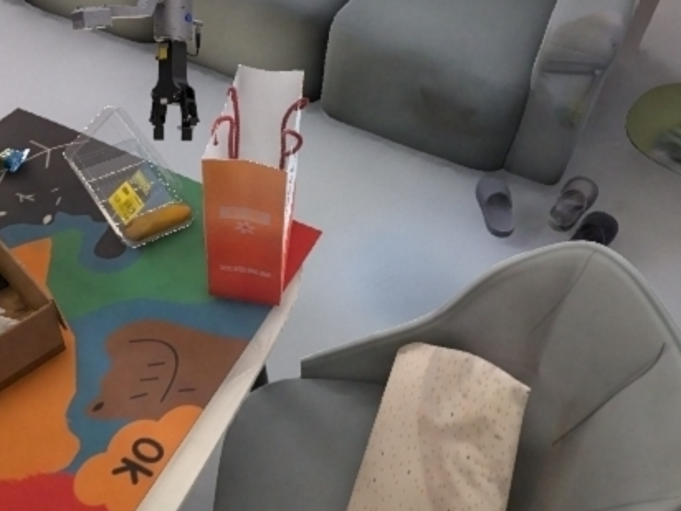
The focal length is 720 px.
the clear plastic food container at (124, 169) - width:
11.8 centimetres
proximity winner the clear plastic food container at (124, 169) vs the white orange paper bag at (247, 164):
The white orange paper bag
